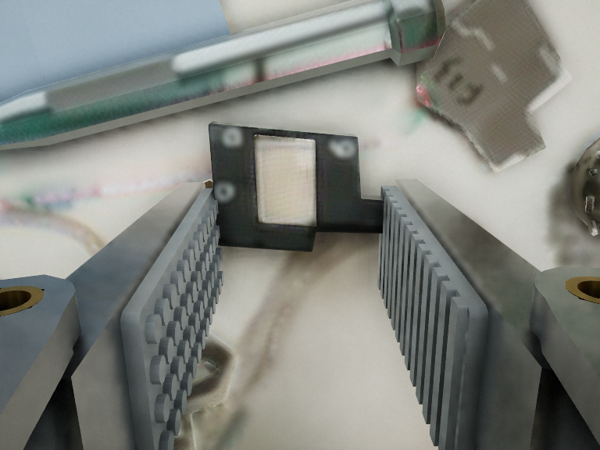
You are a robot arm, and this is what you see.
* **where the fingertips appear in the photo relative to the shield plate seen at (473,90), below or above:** below
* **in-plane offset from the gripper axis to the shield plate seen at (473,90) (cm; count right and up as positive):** (3.6, 2.9)
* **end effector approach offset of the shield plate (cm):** 1.2
